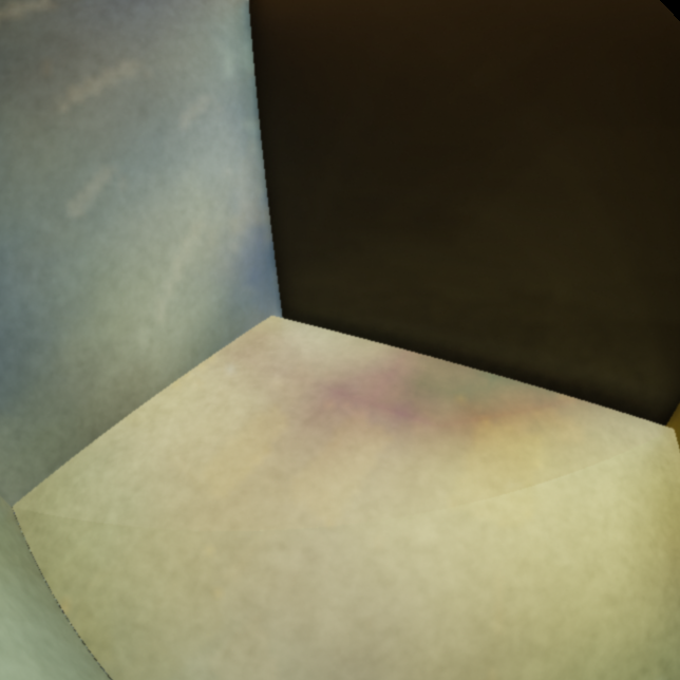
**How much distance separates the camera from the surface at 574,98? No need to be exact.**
4 in

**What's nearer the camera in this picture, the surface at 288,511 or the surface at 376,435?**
the surface at 288,511

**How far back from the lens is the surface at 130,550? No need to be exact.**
4 in

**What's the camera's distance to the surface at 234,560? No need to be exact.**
4 in

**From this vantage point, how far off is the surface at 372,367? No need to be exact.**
8 in

